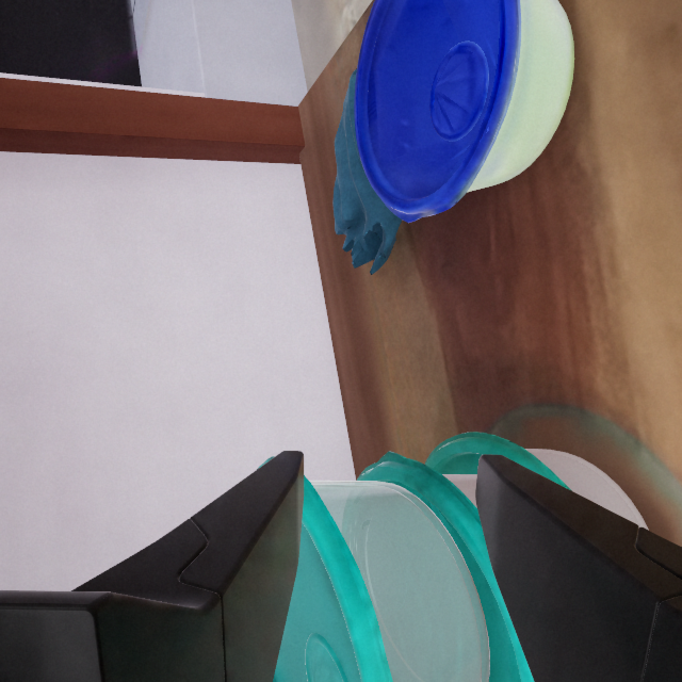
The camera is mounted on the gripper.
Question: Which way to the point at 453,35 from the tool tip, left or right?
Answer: right

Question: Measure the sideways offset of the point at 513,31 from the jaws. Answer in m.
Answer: right: 0.063 metres

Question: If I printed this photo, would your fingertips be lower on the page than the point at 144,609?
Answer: no

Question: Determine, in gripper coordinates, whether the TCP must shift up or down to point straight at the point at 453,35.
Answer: up

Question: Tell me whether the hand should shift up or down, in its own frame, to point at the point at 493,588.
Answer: down

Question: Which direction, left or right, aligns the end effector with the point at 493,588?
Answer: right

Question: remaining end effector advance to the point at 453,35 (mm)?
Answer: 200 millimetres

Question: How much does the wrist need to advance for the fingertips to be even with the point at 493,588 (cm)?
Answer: 6.6 centimetres

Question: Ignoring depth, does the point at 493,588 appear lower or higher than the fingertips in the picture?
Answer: lower

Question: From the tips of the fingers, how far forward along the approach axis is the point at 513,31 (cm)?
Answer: 15.9 centimetres

